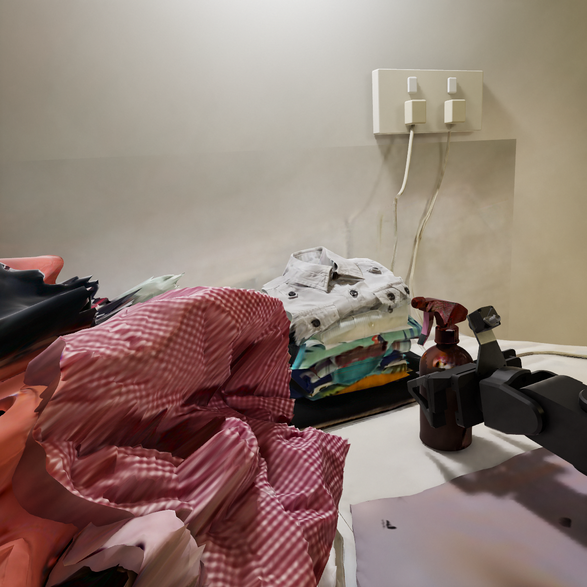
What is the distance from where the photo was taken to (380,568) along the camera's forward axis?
489 millimetres

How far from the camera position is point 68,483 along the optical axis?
292 millimetres

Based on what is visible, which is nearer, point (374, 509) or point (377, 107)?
point (374, 509)

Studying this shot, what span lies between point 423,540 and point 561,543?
134 mm

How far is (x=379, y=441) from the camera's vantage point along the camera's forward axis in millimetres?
720

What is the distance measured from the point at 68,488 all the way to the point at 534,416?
0.439 m

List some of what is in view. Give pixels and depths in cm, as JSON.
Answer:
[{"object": "pink gingham shirt", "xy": [236, 472], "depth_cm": 30.9}, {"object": "folded cream shirt", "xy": [359, 329], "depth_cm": 79.5}, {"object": "folded mint shirt", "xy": [302, 356], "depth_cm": 77.5}, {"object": "folded multicolour shirt", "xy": [389, 351], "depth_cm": 82.7}, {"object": "pale pink cloth", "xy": [152, 546], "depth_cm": 27.6}, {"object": "cream iron cord", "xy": [412, 131], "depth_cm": 101.2}]

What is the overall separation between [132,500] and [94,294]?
0.255 m

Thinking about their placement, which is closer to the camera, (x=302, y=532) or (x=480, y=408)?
(x=302, y=532)

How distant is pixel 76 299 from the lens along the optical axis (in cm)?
38.3

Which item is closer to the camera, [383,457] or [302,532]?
[302,532]

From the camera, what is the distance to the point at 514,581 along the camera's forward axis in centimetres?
46.3

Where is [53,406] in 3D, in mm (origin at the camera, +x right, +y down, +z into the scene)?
(-149, 70, 316)

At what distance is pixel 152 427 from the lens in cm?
35.3

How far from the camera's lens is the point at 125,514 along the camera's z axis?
29.3 centimetres

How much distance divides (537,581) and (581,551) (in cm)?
6.7

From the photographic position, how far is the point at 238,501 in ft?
1.052

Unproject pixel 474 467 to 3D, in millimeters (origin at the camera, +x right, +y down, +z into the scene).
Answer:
(230, 222, 647)
